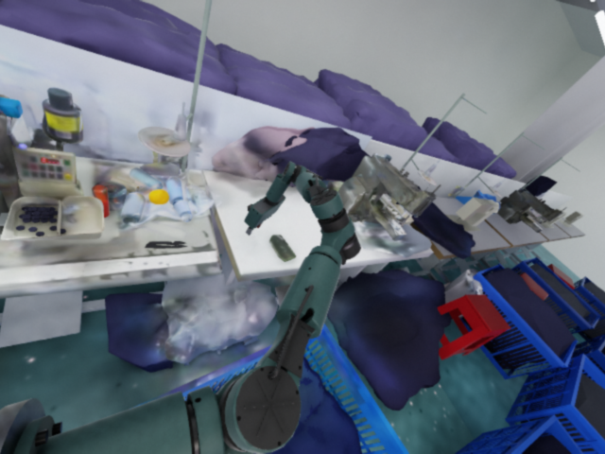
The whitish plastic bag located at (211, 313) is at a depth of 1.170 m.
The pale blue cylinder located at (130, 202) has a depth from the camera of 0.813 m.
When the spot at (148, 370) and the spot at (22, 235) are compared by camera distance, the farther is the spot at (148, 370).
Measured from the camera, the farther of the spot at (183, 306) and the beige control panel located at (50, 173) is the spot at (183, 306).
Between the spot at (238, 117) and the beige tray located at (89, 226), the one that comes first in depth is the beige tray located at (89, 226).
From where the picture was taken, the spot at (369, 429) is about 1.064 m away.
Given the spot at (72, 281) and the spot at (82, 351), the farther one from the lens is the spot at (82, 351).
